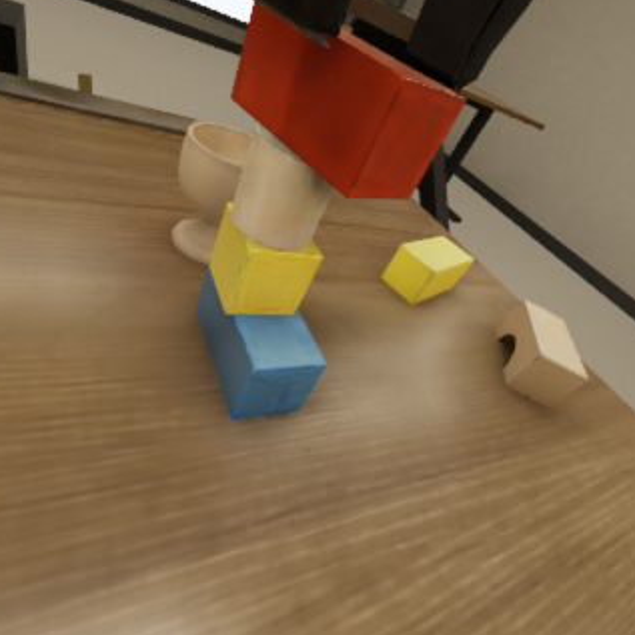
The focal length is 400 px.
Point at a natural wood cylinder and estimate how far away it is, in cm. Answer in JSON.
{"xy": [291, 215], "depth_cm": 12.5}
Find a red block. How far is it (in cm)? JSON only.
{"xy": [357, 99], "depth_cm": 9.6}
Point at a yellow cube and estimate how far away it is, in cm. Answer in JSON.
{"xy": [253, 277], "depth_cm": 13.6}
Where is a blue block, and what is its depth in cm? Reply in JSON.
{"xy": [291, 367], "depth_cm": 13.9}
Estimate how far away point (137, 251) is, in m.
0.20
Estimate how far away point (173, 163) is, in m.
0.28
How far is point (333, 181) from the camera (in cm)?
10.6
